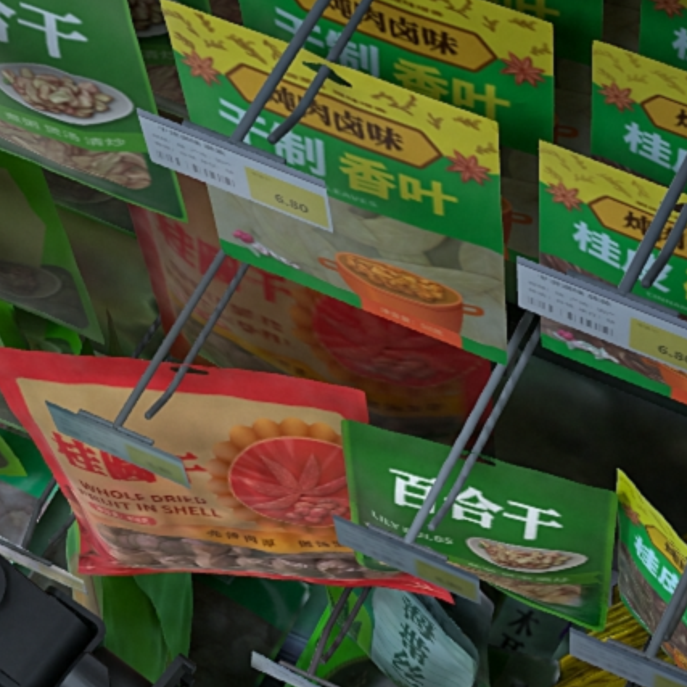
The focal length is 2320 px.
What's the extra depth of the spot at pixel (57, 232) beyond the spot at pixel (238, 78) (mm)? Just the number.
473
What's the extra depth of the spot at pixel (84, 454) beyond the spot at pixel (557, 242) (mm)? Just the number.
393
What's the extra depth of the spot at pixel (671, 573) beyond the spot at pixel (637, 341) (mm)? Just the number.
387
